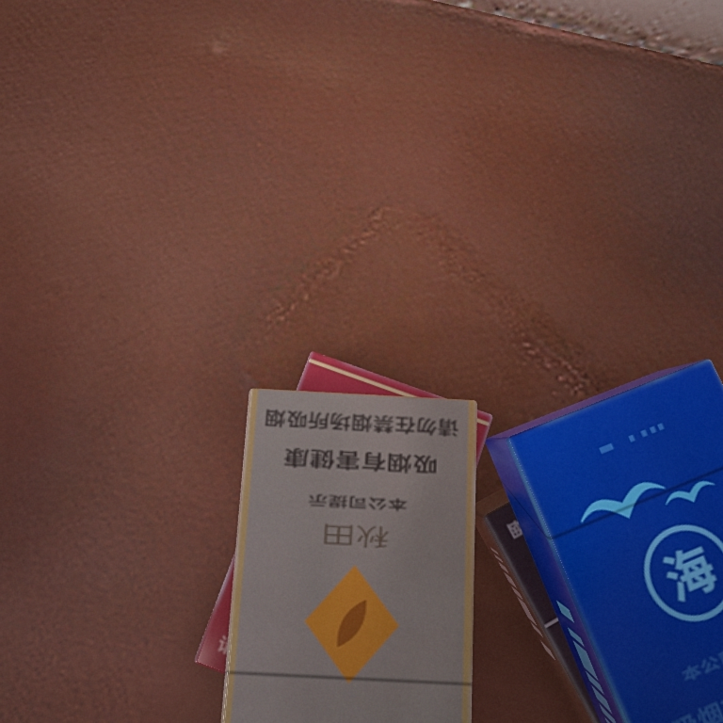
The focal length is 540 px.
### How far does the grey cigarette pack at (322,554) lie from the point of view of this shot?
124 millimetres, roughly.

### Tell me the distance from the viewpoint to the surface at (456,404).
It's about 130 millimetres away.

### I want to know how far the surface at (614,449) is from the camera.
Around 129 millimetres.

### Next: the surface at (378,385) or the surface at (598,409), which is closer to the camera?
It looks like the surface at (598,409) is nearer.

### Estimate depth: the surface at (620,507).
Looks like 127 millimetres.

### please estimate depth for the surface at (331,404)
Depth: 130 millimetres.

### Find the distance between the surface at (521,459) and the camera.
About 128 millimetres.

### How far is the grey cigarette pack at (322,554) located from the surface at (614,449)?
Estimated: 73 millimetres.

